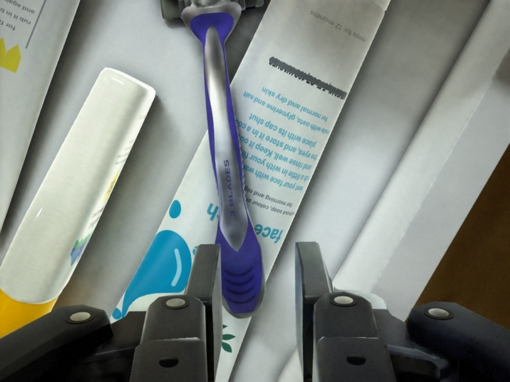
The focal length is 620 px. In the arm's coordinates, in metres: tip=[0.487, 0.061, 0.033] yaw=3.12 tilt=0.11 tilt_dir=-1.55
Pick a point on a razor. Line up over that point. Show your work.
Razor: pixel (212, 26)
Spot straight below the gripper: (258, 248)
Offset right in the image ≈ -0.017 m
Offset up in the image ≈ 0.077 m
Image right, in the arm's axes = (cos(yaw), sin(yaw)) = (cos(3.12), sin(3.12)) = (-1.000, 0.022)
Image up, in the arm's axes = (-sin(yaw), cos(yaw)) = (-0.022, -1.000)
Move = offset right * image right + offset up * image up = -0.017 * (-1.000, 0.022) + 0.077 * (-0.022, -1.000) = (0.015, -0.077) m
New position = tip + move = (0.487, 0.061) + (0.015, -0.077) = (0.502, -0.016) m
Distance to move = sqrt(0.015^2 + (-0.077)^2) = 0.078 m
Lined up before the move (within 0.02 m)? 0.078 >= 0.02, so no
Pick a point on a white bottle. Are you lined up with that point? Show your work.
White bottle: pixel (47, 268)
Spot straight below the gripper: (258, 248)
Offset right in the image ≈ -0.074 m
Offset up in the image ≈ -0.008 m
Image right, in the arm's axes = (cos(yaw), sin(yaw)) = (cos(3.12), sin(3.12)) = (-1.000, 0.022)
Image up, in the arm's axes = (-sin(yaw), cos(yaw)) = (-0.022, -1.000)
Move = offset right * image right + offset up * image up = -0.074 * (-1.000, 0.022) + (-0.008) * (-0.022, -1.000) = (0.074, 0.006) m
New position = tip + move = (0.487, 0.061) + (0.074, 0.006) = (0.561, 0.067) m
Distance to move = sqrt(0.074^2 + 0.006^2) = 0.074 m
Lined up (within 0.02 m)? 0.074 >= 0.02, so no
